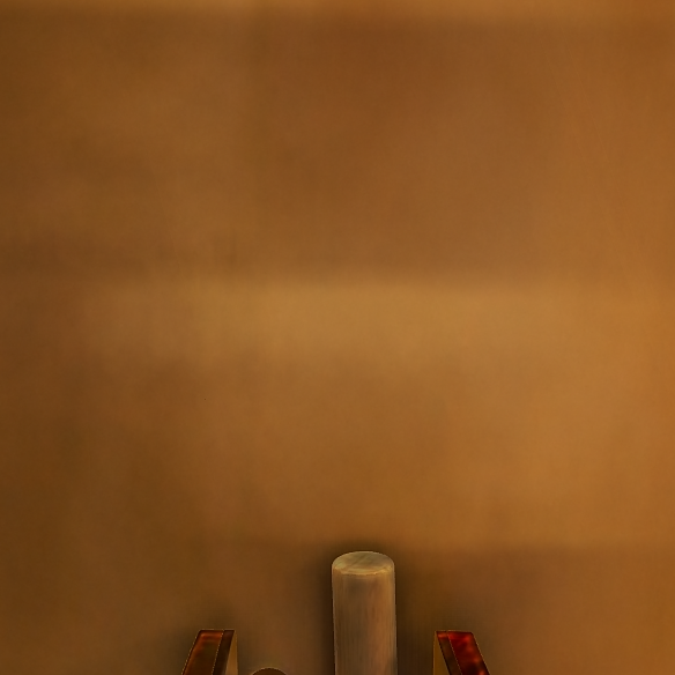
<question>how far away is point x=332, y=517 from the camera in this shot
No need to be exact.</question>
<answer>6 inches</answer>
<question>Checking: how far is point x=169, y=204 from my camera right now? No need to be exact.</question>
<answer>5 inches</answer>
<question>How far does the camera sit from point x=445, y=151? No need to be exact.</question>
<answer>5 inches</answer>
